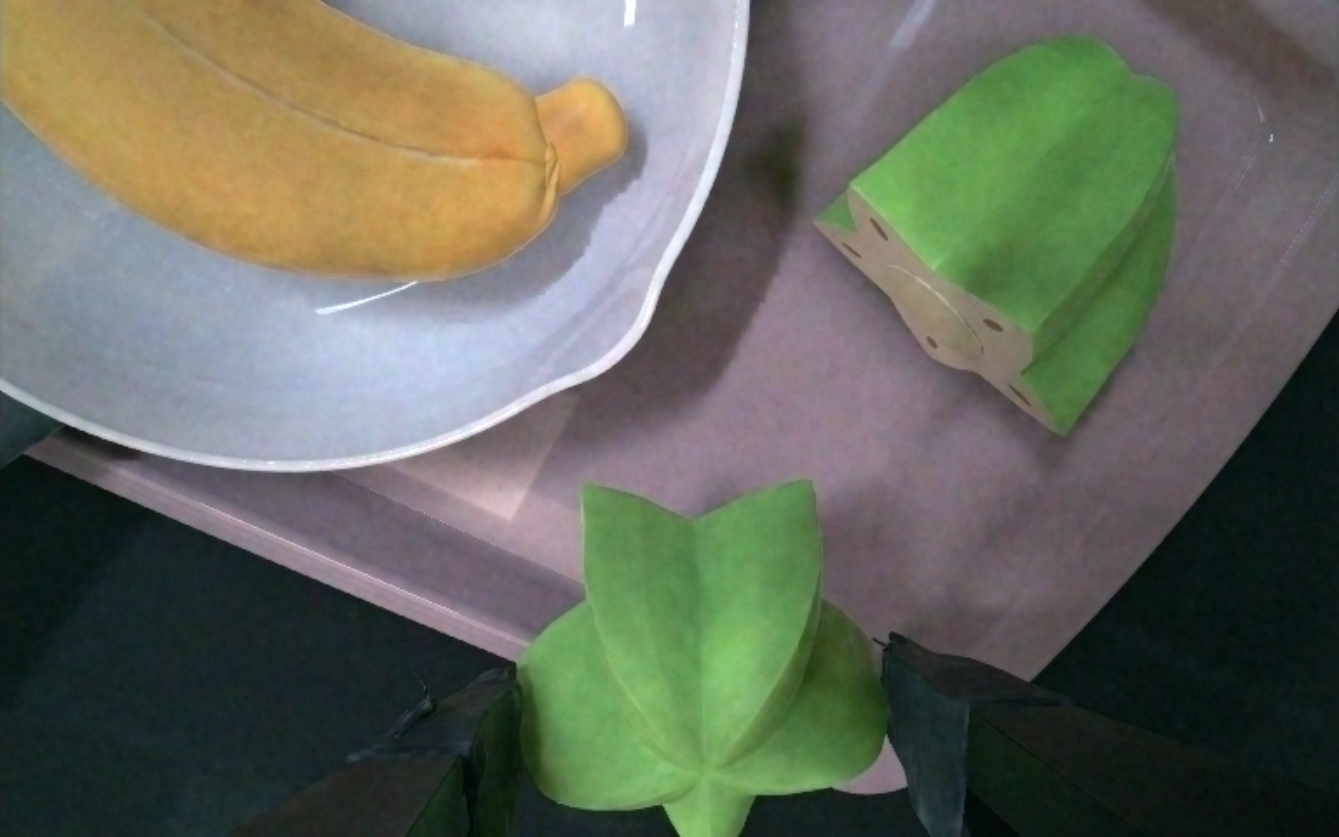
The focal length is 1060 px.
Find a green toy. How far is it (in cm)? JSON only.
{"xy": [722, 665], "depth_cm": 11.8}
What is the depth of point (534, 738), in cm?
13.0
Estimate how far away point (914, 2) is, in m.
0.151
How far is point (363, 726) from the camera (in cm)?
19.9
